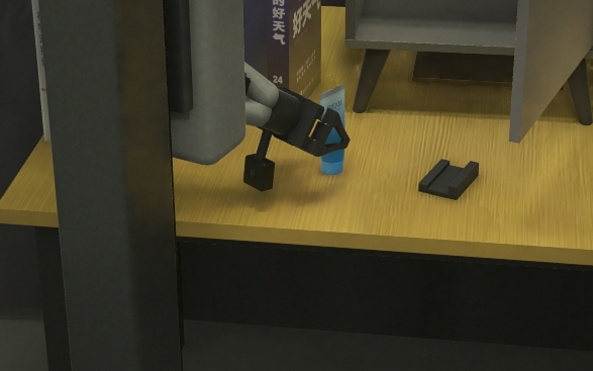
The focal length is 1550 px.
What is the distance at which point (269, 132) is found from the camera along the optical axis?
212.4cm

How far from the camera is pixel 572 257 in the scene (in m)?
2.070

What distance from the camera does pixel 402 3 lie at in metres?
2.467

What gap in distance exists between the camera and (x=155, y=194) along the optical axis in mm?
1813

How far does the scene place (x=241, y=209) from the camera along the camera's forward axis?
2158 mm

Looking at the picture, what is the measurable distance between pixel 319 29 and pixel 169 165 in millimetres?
713

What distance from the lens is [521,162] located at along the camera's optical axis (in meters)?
2.278

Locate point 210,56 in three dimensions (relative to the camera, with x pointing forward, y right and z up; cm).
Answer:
(179.5, -9.9, 14.9)

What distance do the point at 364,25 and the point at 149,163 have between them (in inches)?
27.50

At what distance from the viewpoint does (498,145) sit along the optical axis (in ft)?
7.632

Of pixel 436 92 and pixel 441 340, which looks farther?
pixel 441 340

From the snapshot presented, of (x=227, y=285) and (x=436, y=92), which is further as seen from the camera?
(x=227, y=285)

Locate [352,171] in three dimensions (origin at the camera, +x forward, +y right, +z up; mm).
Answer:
(2255, 81, 21)

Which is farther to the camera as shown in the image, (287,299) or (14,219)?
(287,299)

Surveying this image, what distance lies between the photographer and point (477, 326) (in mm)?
3084

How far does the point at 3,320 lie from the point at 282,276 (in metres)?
0.612

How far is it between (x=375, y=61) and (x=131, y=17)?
74.9cm

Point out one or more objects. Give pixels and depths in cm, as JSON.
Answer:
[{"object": "black holder", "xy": [443, 184], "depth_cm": 220.2}]
